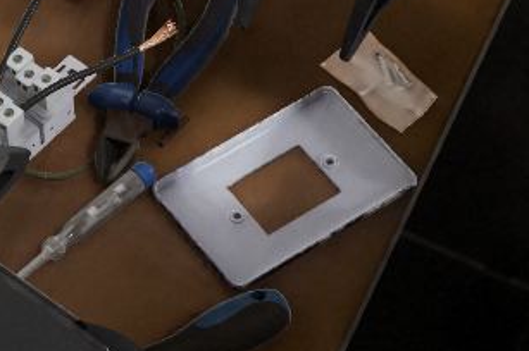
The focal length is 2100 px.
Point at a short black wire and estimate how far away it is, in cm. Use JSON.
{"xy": [169, 30], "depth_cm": 103.0}
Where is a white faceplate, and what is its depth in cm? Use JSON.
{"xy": [252, 257], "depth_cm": 108.0}
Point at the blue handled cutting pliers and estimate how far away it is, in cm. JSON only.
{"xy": [111, 162], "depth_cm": 111.0}
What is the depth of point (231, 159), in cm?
111.7
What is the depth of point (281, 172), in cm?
111.4
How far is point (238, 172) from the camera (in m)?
1.113
